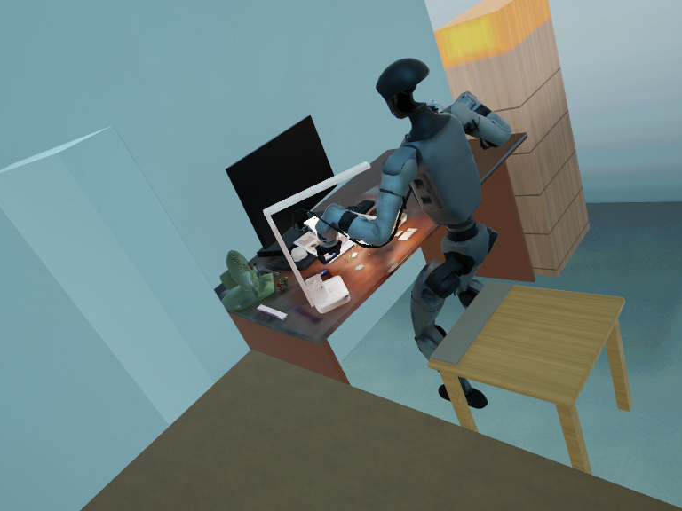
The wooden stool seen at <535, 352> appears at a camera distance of 5 feet.
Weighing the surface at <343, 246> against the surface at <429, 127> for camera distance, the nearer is the surface at <429, 127>.
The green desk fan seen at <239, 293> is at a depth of 6 feet.
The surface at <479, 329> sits 5 feet from the camera.
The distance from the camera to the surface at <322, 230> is 5 feet.
